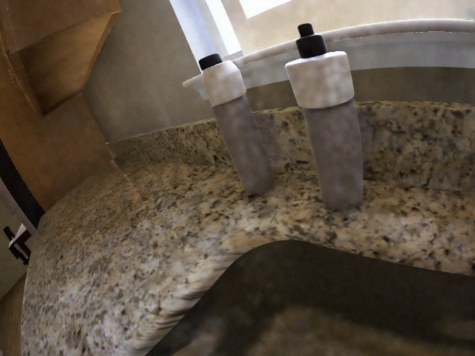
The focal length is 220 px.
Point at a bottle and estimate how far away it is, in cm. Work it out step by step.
Position in the image: (243, 122)
Opposite edges: (219, 129), (254, 117)
Size in the image = sqrt((254 - 219)^2 + (129 - 117)^2) = 37 px
Real size ≈ 5.2 cm
Depth = focal length * real size / size in the image = 220 * 5.2 / 37 = 30.9 cm
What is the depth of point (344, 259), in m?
0.231
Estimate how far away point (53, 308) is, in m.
0.250
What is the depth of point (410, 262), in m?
0.165
